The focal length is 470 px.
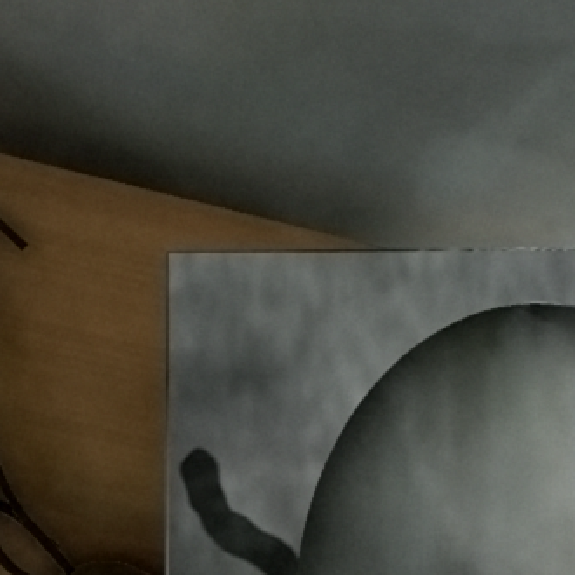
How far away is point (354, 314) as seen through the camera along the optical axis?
0.239ft

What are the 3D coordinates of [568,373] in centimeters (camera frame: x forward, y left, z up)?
(8.9, -4.8, -1.7)

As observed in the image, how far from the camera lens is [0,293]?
18.9cm

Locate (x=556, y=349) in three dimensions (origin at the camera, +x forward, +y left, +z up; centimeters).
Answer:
(8.9, -4.5, -1.3)

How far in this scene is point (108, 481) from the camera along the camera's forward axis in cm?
18.0

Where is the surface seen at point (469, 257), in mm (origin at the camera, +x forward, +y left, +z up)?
(77, -26, 3)

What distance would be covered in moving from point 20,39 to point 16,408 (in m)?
0.134

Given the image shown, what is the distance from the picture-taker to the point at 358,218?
250mm

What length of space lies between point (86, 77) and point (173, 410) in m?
0.154

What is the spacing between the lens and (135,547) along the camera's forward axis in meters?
0.176

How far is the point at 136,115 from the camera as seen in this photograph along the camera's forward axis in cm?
19.6

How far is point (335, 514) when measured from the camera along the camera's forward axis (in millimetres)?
82

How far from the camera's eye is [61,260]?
196mm

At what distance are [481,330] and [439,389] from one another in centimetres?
1.2

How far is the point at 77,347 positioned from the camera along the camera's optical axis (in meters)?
0.189
